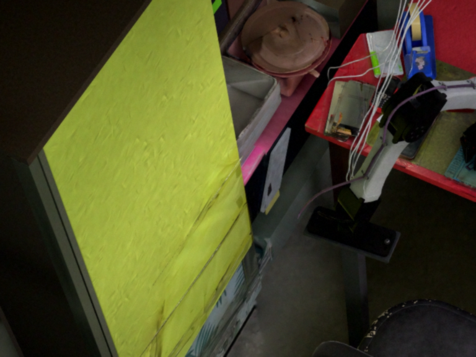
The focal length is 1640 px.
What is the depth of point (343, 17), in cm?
424.6
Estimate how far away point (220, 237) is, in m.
3.98
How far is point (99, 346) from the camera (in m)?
3.53
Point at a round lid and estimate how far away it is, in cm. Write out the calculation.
Pixel: (303, 36)
Edges: (241, 36), (329, 36)
Apparent size = 329 - 241 = 88 px
Real size ~ 22.4 cm
Distance from the camera = focal length * real size / apparent size = 1640 * 22.4 / 88 = 417.5 cm
